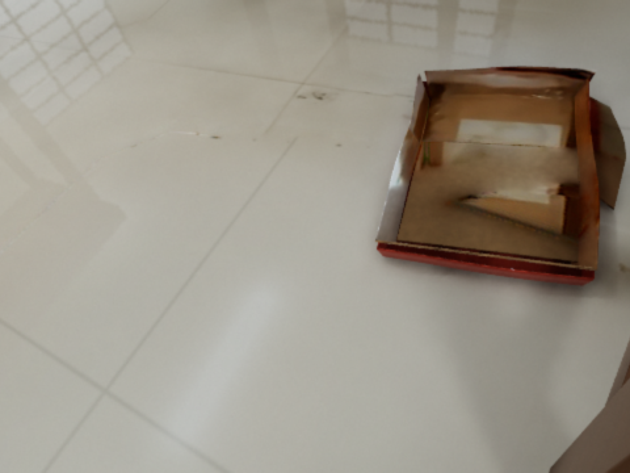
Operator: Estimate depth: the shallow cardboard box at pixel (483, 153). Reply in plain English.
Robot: About 65.6 centimetres from the camera.
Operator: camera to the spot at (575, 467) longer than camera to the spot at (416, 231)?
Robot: no
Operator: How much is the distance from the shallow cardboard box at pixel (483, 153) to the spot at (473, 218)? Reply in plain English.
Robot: The distance is about 11.3 centimetres.
